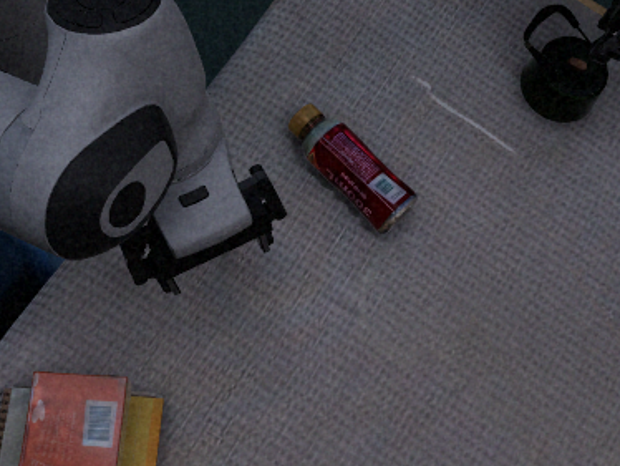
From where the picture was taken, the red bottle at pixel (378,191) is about 90.9 cm away.
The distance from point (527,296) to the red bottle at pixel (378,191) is 21.3 cm.
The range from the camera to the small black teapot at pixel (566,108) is 99.4 cm.
